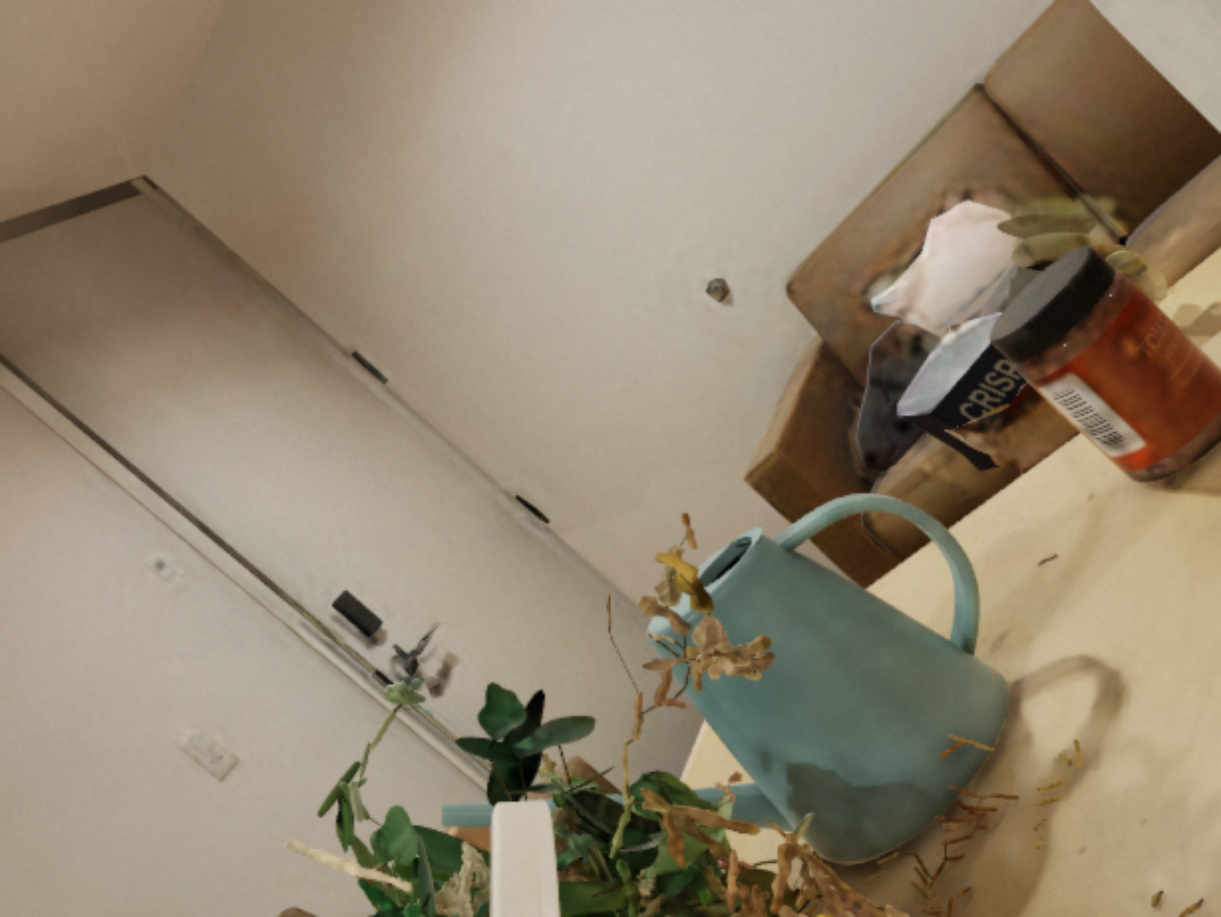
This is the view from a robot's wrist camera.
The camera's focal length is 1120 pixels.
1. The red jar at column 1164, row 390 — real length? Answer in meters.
0.105 meters
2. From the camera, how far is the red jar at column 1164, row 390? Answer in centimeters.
62.3 centimeters
